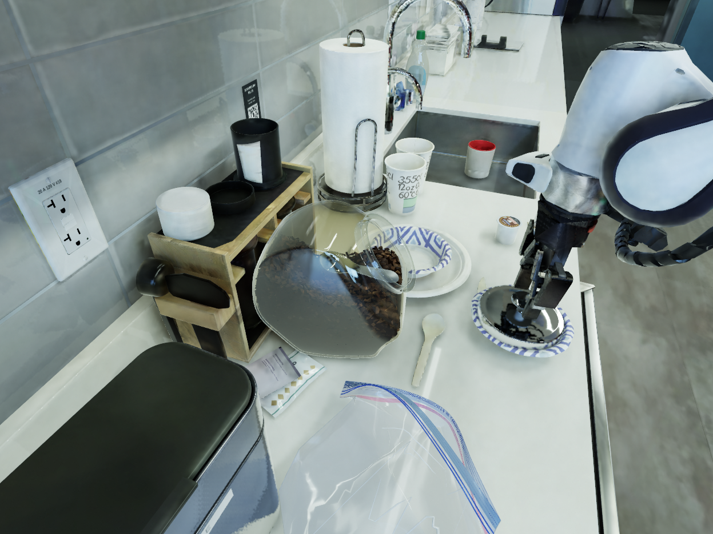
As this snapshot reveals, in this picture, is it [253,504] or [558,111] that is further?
[558,111]

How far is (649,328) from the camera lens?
6.327 ft

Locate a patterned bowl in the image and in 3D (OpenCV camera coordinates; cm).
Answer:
(561,343), at (29.9, 11.1, 64.6)

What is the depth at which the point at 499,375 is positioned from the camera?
25.30 inches

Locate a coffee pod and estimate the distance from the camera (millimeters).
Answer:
[513, 223], 884 millimeters

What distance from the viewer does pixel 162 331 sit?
0.632m

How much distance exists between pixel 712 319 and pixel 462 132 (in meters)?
1.453

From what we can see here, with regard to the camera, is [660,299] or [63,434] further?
[660,299]

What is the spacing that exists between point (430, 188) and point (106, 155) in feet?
2.464

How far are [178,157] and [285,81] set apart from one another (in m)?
0.339

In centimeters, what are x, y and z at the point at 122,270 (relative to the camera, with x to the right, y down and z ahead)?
(-30.0, 0.4, 56.5)

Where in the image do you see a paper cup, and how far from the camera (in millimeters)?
(401, 193), 948 millimeters

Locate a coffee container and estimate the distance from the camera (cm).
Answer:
(334,296), 57.8 cm

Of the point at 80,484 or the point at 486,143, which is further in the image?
the point at 486,143

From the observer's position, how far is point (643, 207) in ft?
1.271

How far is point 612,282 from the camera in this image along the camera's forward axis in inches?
85.49

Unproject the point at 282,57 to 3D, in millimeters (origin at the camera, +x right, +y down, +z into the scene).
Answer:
(-139, -393, 831)

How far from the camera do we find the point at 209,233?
576mm

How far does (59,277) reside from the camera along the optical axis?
1.549 ft

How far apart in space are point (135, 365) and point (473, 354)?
1.558ft

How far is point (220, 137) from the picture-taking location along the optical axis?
0.703 meters
